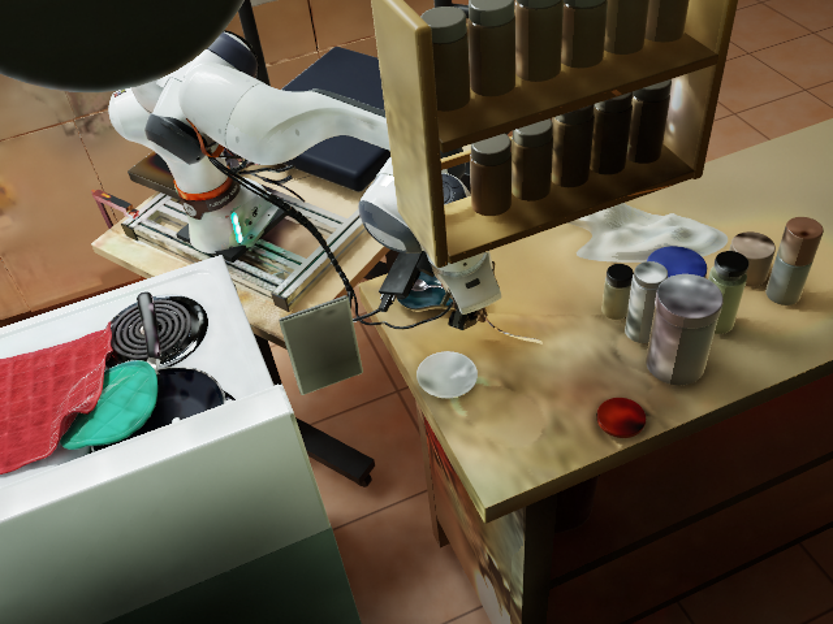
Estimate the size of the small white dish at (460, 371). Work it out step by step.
Actual size ≈ 9.8 cm
Edges: (416, 374), (477, 374)
Apparent size = 477 − 416 = 61 px
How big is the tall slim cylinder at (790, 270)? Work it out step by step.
Actual size ≈ 15.7 cm
Edges: (779, 304), (808, 217)
Apparent size = √((808 − 779)² + (304 − 217)²) = 92 px
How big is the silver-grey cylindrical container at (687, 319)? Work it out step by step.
Actual size ≈ 17.7 cm
Edges: (666, 383), (696, 275)
Apparent size = √((696 − 666)² + (383 − 275)²) = 112 px
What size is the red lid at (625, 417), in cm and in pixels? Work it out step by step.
Actual size ≈ 7.6 cm
Edges: (596, 417), (646, 417)
Apparent size = 646 − 596 = 50 px
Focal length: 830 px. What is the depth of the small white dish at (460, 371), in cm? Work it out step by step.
Depth = focal length × actual size ÷ apparent size = 830 × 9.8 ÷ 61 = 133.3 cm
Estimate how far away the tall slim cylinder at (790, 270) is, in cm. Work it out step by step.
Depth = focal length × actual size ÷ apparent size = 830 × 15.7 ÷ 92 = 141.6 cm
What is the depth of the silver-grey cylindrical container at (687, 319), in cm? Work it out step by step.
Depth = focal length × actual size ÷ apparent size = 830 × 17.7 ÷ 112 = 131.2 cm
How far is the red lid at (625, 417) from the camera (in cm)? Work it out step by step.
Depth = focal length × actual size ÷ apparent size = 830 × 7.6 ÷ 50 = 126.2 cm
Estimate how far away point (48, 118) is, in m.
2.347
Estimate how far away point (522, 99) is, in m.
0.763
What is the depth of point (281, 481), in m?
1.093
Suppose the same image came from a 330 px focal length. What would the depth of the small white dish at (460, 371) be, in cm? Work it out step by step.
Depth = focal length × actual size ÷ apparent size = 330 × 9.8 ÷ 61 = 53.0 cm
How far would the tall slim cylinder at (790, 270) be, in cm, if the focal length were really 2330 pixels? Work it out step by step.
Depth = focal length × actual size ÷ apparent size = 2330 × 15.7 ÷ 92 = 397.6 cm
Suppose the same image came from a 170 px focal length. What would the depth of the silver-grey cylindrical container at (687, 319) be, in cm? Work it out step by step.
Depth = focal length × actual size ÷ apparent size = 170 × 17.7 ÷ 112 = 26.9 cm
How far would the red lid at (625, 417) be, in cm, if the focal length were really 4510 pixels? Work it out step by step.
Depth = focal length × actual size ÷ apparent size = 4510 × 7.6 ÷ 50 = 685.5 cm
